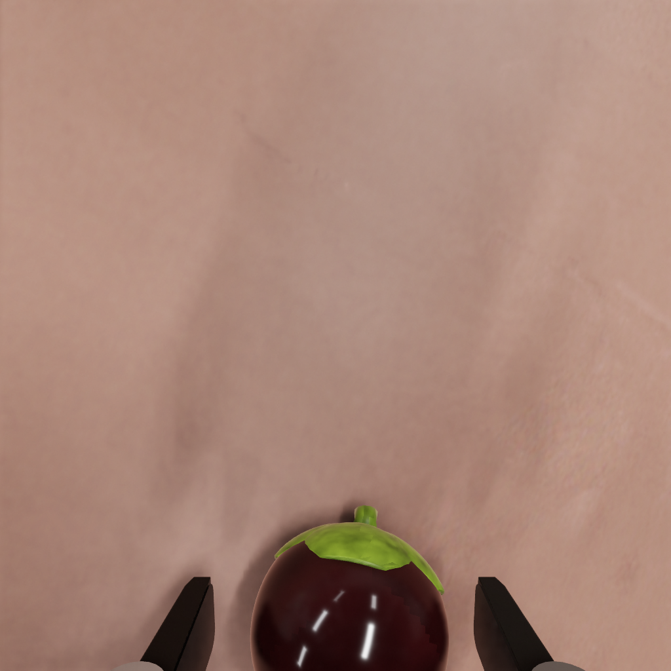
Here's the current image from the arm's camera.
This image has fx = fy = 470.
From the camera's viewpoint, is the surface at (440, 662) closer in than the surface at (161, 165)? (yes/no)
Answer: Yes.
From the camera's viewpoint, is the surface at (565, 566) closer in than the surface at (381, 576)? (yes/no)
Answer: No.
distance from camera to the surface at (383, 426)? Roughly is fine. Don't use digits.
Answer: Seven inches.
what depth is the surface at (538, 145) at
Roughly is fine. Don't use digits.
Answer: Seven inches.
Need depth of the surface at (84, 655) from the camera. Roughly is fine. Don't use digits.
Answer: Seven inches.
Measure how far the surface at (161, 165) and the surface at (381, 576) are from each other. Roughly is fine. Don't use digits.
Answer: Six inches.
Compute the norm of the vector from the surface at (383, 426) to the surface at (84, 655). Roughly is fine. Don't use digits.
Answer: Five inches.
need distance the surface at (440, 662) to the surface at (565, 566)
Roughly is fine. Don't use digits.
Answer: Three inches.
